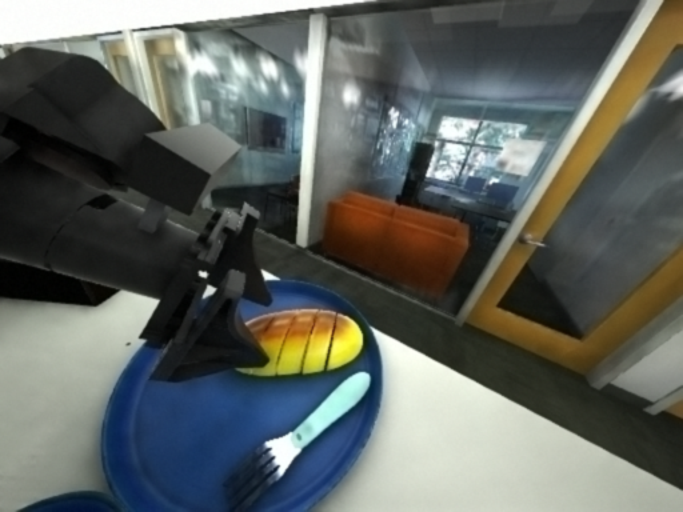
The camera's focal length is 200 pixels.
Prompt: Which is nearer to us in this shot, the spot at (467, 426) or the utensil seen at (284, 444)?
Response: The utensil seen at (284, 444).

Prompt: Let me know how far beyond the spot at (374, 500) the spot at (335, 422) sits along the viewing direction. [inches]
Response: About 1.4 inches.

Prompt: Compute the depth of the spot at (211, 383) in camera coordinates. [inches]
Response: About 7.7 inches.

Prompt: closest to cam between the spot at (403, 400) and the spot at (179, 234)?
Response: The spot at (179, 234).

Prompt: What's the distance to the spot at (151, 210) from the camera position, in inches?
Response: About 5.0 inches.

